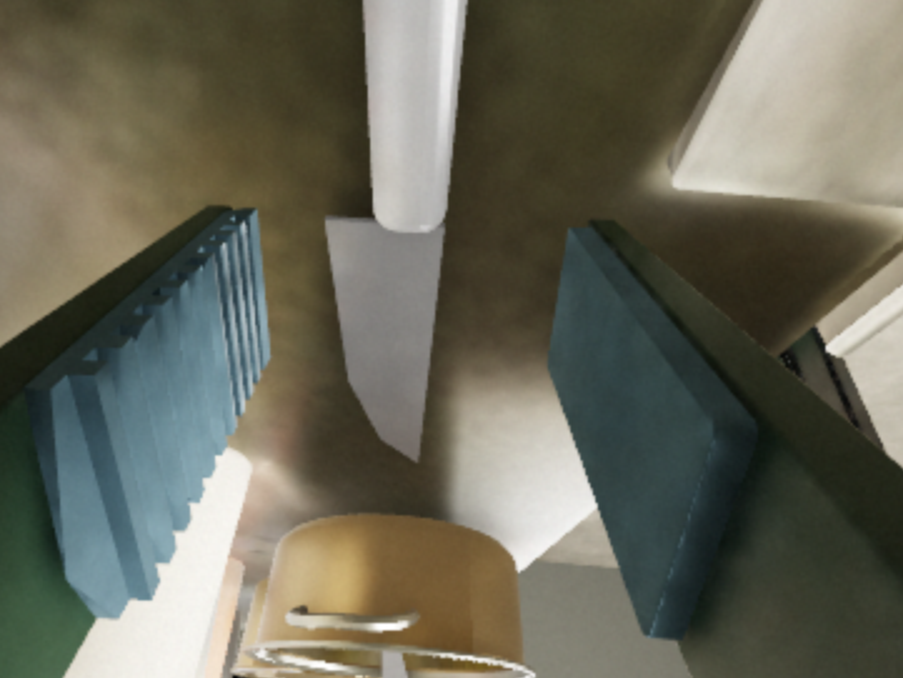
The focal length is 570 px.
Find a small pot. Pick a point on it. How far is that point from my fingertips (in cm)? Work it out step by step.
Where the fingertips would meet: pixel (406, 293), depth ≈ 8.5 cm
Small pot: pixel (318, 596), depth ≈ 36.9 cm
Forward = object depth − fingertip depth = 36.9 − 8.5 = 28.4 cm
Right of the fingertips ≈ -5.3 cm
Down from the fingertips ≈ 18.1 cm
Total distance = √(forward² + right² + down²) = √(28.4² + (-5.3)² + 18.1²) = 34.1 cm
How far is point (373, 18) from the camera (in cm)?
10.9
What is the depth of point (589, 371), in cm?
6.7
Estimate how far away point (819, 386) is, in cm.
81.5
